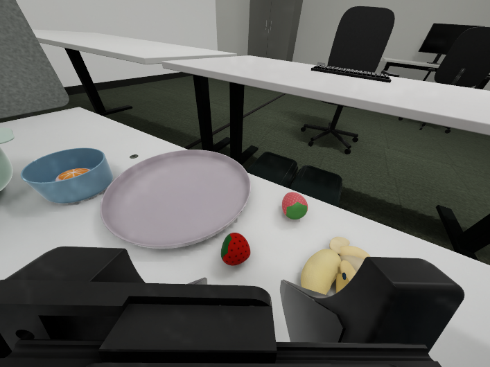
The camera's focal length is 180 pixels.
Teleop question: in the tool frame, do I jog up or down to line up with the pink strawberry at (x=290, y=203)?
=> Down
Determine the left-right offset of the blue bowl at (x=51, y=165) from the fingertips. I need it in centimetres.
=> Left: 38.1cm
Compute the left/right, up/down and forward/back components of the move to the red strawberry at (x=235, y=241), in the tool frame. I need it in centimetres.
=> Left: 1.6cm, then down: 3.0cm, then forward: 9.0cm
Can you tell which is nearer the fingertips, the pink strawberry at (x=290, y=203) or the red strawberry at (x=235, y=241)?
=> The red strawberry
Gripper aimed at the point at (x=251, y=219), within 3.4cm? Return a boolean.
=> False
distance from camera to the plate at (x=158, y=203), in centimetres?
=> About 33.2cm
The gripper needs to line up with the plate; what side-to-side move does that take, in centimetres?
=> Left: 17.0cm
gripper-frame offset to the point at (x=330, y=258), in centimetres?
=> Right: 11.2cm, then down: 4.8cm, then forward: 7.4cm
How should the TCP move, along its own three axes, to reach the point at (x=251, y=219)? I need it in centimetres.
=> Right: 0.5cm, then down: 4.9cm, then forward: 17.2cm
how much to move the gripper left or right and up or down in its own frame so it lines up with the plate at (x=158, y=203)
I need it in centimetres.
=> Left: 17.0cm, then down: 2.3cm
